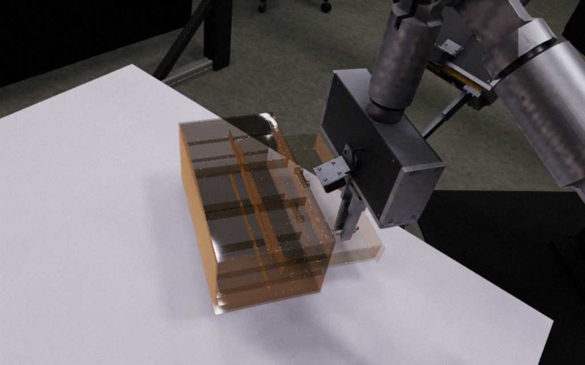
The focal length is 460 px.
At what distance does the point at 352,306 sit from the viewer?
567mm

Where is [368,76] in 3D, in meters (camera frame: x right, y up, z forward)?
(0.081, 0.113, 0.495)

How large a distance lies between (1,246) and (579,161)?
60.7 cm

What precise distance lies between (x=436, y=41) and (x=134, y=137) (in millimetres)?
474

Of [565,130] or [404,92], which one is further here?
[404,92]

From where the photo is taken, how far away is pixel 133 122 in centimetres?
75.8

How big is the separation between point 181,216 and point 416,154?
13.73 inches

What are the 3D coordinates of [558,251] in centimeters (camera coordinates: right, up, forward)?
(59.0, -15.3, 102.7)

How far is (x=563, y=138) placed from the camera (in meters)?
0.324

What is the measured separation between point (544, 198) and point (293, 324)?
906 millimetres

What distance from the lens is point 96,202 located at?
0.628 m

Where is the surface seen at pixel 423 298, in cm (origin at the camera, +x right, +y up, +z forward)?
(16.6, -14.8, 58.9)

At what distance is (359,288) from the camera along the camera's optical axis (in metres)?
0.587

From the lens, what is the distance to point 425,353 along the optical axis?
1.758 ft

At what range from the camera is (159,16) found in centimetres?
188.0

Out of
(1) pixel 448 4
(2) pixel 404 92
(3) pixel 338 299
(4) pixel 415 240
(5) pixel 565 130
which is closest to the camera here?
(5) pixel 565 130

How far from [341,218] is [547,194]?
857 mm

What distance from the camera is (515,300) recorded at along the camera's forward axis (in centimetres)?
60.7

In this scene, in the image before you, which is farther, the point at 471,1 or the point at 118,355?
the point at 118,355

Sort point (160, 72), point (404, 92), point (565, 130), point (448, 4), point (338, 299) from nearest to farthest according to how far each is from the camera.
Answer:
1. point (565, 130)
2. point (448, 4)
3. point (404, 92)
4. point (338, 299)
5. point (160, 72)

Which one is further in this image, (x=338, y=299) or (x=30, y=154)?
(x=30, y=154)

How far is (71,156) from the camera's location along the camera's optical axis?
2.242 feet

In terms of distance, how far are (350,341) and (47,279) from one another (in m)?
0.358
